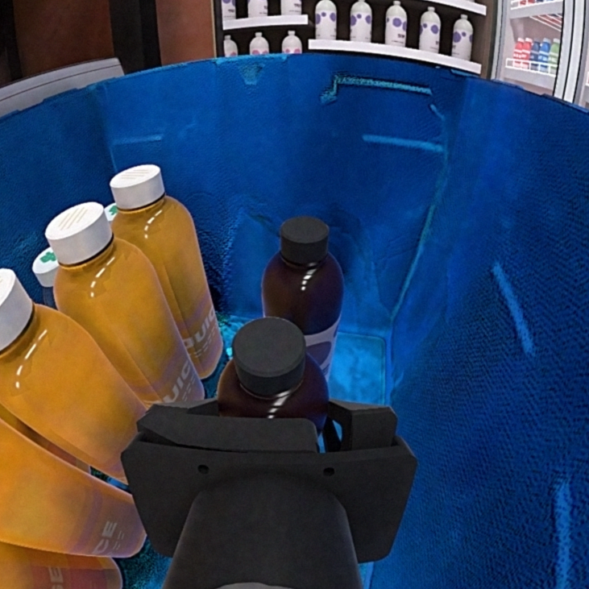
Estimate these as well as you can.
<question>Is the white capped juice bottle seen at x=68, y=369 nearer than 62 millimetres to the camera or not? Reply YES or NO.</question>
<answer>NO</answer>
<question>Depth to point x=563, y=429, please.</question>
<answer>68 millimetres</answer>
<question>What distance separates point x=531, y=373 from the camera?</question>
<answer>96 millimetres</answer>
<question>Depth estimate for point x=291, y=483, please.</question>
<answer>82 millimetres</answer>
<question>From the camera, how far is point x=387, y=126?</question>
<answer>219 millimetres</answer>
